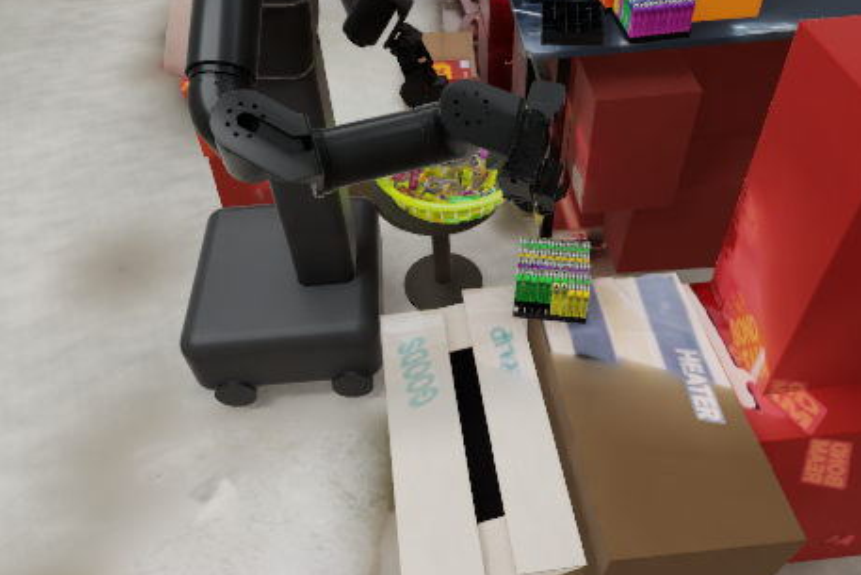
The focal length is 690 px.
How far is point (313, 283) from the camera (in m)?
1.619
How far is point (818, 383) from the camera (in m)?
1.059
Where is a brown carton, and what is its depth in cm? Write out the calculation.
Location: (503, 487)
Edges: (394, 494), (564, 479)
Size in the image = √((564 - 394)² + (494 - 479)²) = 171 px
Actual size ≈ 24.8 cm
Depth = focal length × actual size / size in the image = 690 × 24.8 / 171 = 100.1 cm
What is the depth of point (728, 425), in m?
1.023
